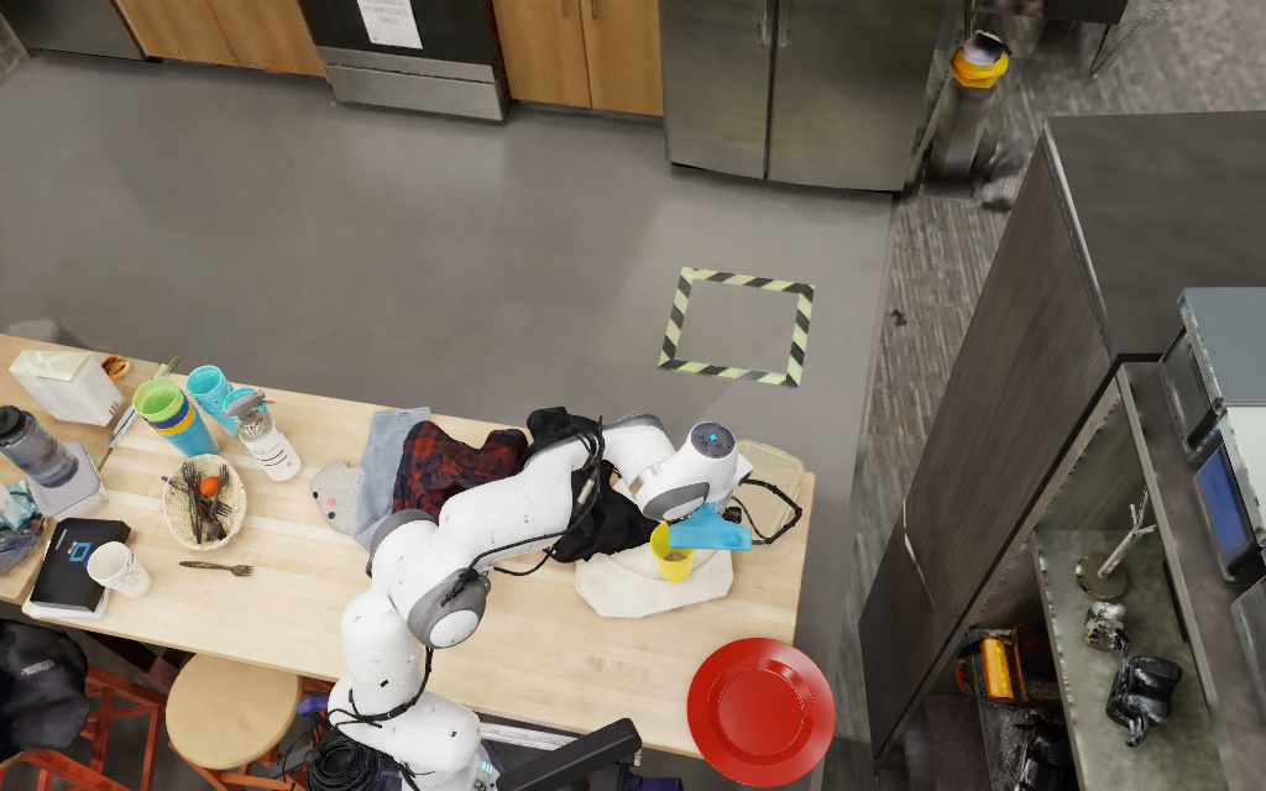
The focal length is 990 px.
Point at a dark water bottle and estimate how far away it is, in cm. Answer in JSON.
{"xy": [36, 462], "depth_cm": 198.5}
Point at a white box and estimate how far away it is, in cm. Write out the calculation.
Location: (95, 403)
Edges: (40, 351), (107, 423)
Size in the image = sqrt((107 - 40)^2 + (423 - 351)^2) = 98 px
Real size: about 20.1 cm
Depth = focal length * real size / size in the image = 990 * 20.1 / 98 = 203.1 cm
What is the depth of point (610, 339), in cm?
347.8
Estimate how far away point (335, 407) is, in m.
2.210
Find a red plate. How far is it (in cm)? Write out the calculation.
Location: (738, 693)
Edges: (760, 637), (760, 787)
Size in the image = 787 - 637 = 150 px
Real size: about 26.1 cm
Depth = focal length * real size / size in the image = 990 * 26.1 / 150 = 172.3 cm
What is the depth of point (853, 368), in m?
3.351
